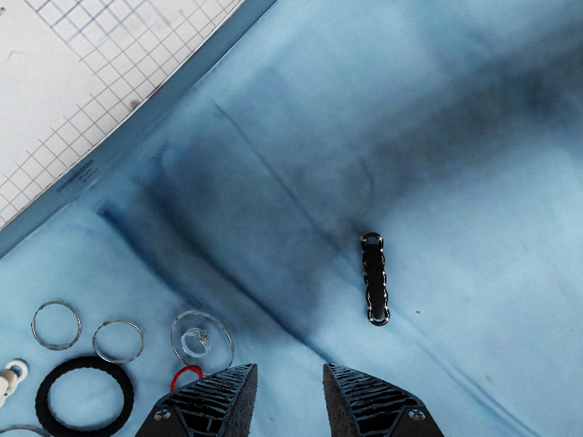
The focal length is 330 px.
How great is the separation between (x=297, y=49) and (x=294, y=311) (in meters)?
0.153

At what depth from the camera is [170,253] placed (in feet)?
0.625

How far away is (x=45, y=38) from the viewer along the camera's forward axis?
0.178m

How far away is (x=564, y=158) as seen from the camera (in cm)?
16.8

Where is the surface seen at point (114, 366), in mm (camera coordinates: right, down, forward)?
(-110, 92, 204)

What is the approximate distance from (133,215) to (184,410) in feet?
0.428

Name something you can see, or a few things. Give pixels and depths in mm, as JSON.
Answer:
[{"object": "silver beaded ring", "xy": [206, 347], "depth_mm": 202}, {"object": "white hair clip", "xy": [11, 380], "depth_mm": 199}, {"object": "small silver hoop", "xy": [50, 302], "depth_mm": 198}, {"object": "silver hoop earring", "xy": [230, 341], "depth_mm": 195}, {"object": "black hair barrette", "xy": [376, 287], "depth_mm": 191}, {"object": "black hair tie", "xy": [55, 374], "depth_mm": 196}]

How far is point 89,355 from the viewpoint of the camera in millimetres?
207

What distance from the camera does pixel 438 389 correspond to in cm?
20.0

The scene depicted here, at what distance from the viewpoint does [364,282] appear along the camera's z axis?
19.6 centimetres

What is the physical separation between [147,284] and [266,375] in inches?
3.52

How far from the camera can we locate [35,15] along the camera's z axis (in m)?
0.176

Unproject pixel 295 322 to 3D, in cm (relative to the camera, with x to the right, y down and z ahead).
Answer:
(0.2, 6.0, 19.0)

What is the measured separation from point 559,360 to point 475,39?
179 mm

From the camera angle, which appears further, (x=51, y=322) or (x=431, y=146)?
(x=51, y=322)

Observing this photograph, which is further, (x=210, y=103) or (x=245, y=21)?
(x=210, y=103)

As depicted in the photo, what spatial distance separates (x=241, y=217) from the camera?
0.633 ft
